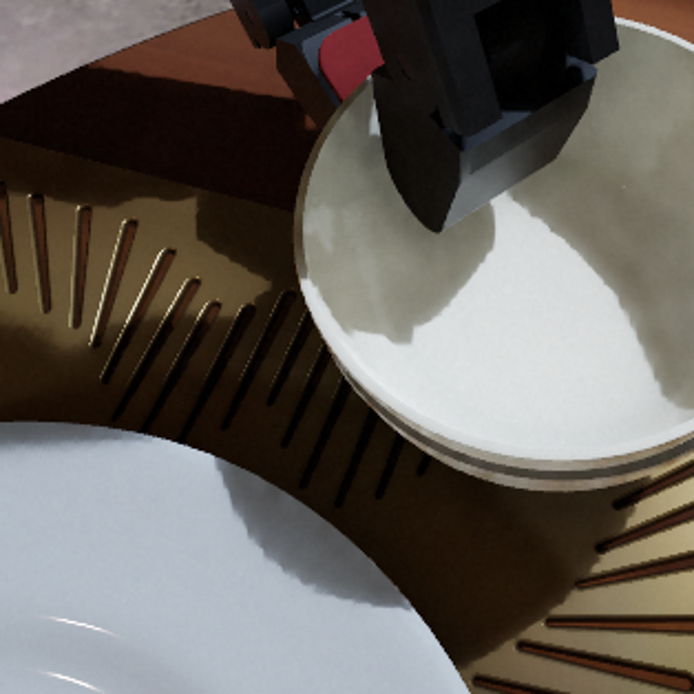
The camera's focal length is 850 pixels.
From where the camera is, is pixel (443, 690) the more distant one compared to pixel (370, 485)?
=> nope
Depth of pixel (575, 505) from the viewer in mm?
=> 228 millimeters
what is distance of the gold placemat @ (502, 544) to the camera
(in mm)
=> 228 millimeters
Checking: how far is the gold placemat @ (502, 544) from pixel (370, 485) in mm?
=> 39 millimeters
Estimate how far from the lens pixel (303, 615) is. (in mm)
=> 206 millimeters
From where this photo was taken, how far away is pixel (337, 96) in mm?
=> 230 millimeters
